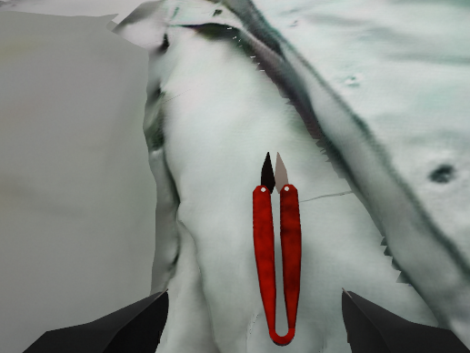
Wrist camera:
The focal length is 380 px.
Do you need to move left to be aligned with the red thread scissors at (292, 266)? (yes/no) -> No.
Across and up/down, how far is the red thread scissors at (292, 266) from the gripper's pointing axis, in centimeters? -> Right 1.7 cm, then down 2.7 cm.
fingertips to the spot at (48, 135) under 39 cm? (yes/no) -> Yes.
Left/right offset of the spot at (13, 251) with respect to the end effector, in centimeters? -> Left 15.3 cm.
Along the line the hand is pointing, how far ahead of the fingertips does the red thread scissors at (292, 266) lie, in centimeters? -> 9.6 cm.
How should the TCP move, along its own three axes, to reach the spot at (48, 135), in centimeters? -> Left 17.4 cm, then up 4.0 cm, then forward 21.3 cm.
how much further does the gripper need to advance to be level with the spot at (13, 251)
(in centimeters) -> 13.5 cm.
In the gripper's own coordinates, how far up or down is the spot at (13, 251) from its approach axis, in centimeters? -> Down 3.2 cm.
